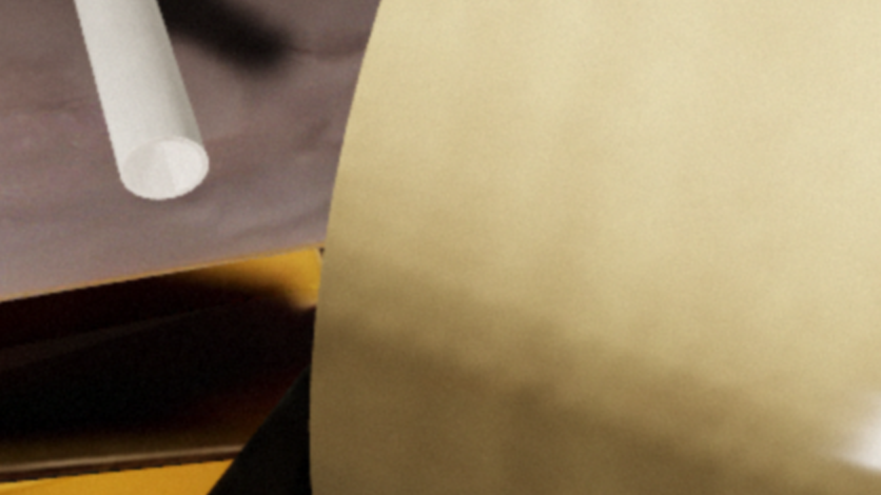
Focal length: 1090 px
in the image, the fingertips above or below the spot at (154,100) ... Below.
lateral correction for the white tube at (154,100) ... Left.
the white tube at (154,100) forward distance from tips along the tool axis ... 0.229 m.
